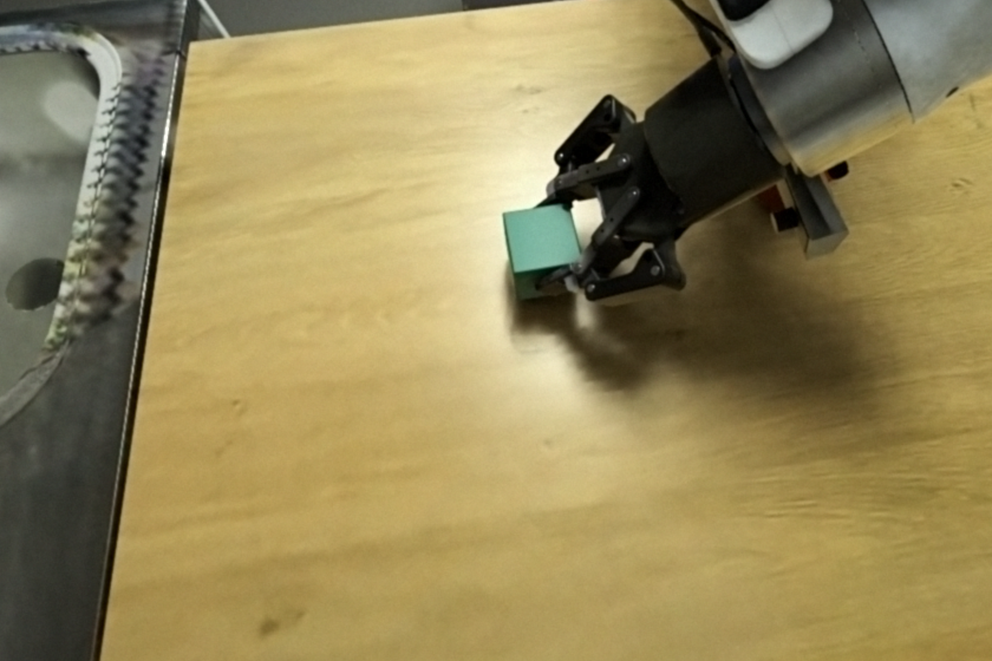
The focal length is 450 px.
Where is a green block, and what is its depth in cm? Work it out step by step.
Pixel: (555, 247)
Endpoints: (508, 256), (579, 244)
Size in the image = √((579 − 508)² + (256 − 244)²) = 72 px
True size ≈ 5.1 cm
Distance from the camera = focal length × true size / size in the image = 450 × 5.1 / 72 = 31.9 cm
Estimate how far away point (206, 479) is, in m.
0.324
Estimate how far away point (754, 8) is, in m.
0.192
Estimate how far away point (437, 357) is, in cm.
35.5
